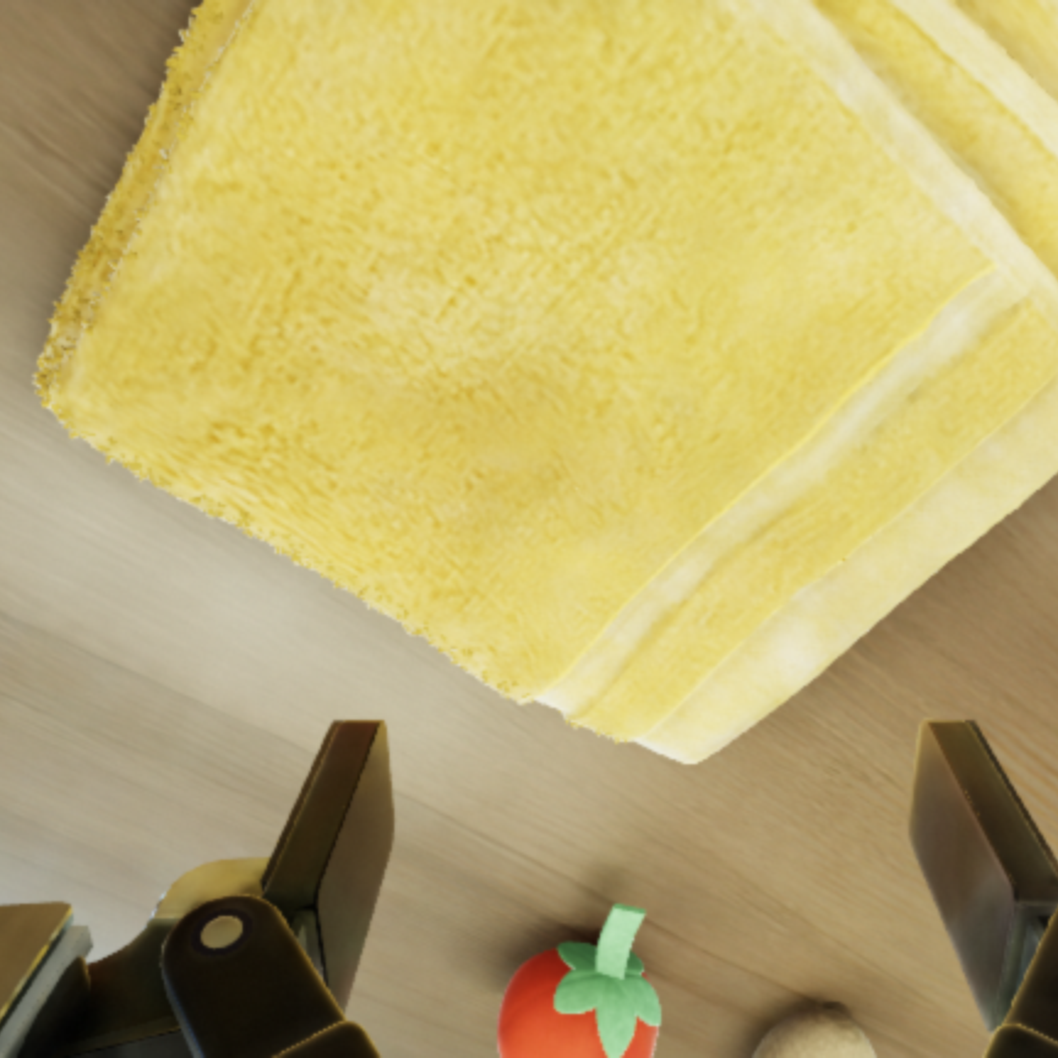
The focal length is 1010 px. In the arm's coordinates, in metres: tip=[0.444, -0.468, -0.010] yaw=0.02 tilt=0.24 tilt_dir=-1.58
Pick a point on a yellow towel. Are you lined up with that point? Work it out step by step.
Yellow towel: at (721, 459)
Where the gripper would land: (642, 503)
Error right in the image ≈ 0.015 m
Error up in the image ≈ 0.011 m
Image right, in the arm's axes = (cos(yaw), sin(yaw)) = (cos(0.02), sin(0.02)) = (1.000, 0.020)
Image up, in the arm's axes = (-sin(yaw), cos(yaw)) = (-0.020, 1.000)
Move = error right × image right + error up × image up = 0.015 × (1.000, 0.020) + 0.011 × (-0.020, 1.000) = (0.015, 0.011) m
Goal = tip + move = (0.444, -0.468) + (0.015, 0.011) = (0.459, -0.457) m
Distance to move = √(0.015² + 0.011²) = 0.019 m
Lined up (within 0.02 m)? 0.019 < 0.02, so yes
